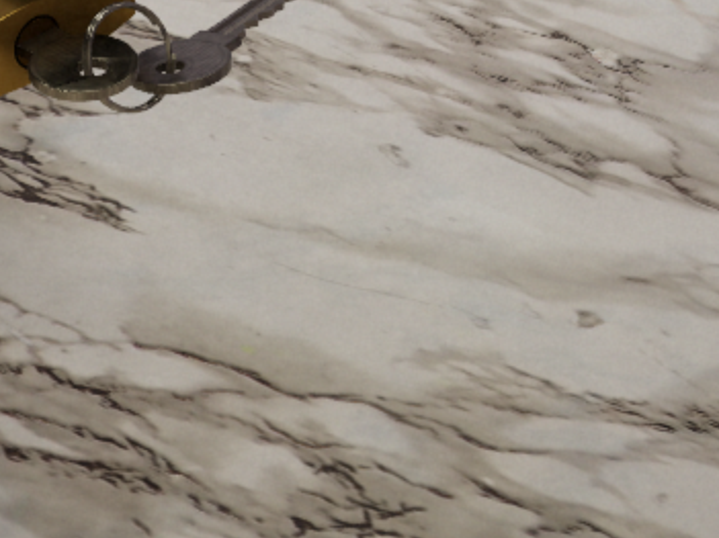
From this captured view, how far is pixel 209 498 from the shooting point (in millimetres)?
358

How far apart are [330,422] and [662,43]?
24.1 centimetres

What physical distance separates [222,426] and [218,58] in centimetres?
11.6

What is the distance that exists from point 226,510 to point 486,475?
54mm

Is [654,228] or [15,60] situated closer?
[15,60]

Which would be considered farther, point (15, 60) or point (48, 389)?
point (48, 389)

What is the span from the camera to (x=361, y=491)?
14.44 inches

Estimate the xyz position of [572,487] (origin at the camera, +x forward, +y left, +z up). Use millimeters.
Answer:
(379, -41, -42)

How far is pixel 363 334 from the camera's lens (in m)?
0.41

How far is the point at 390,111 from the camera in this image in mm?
513

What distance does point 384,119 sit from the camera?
508 millimetres

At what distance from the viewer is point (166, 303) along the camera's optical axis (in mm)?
413

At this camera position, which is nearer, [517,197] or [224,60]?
[224,60]

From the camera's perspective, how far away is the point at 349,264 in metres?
0.44

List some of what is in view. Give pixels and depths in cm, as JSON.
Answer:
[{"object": "keys", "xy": [46, 72], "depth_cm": 26.6}]

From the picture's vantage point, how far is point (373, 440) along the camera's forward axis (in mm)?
382

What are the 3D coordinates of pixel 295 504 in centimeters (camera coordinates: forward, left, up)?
(36.0, 1.2, -4.3)
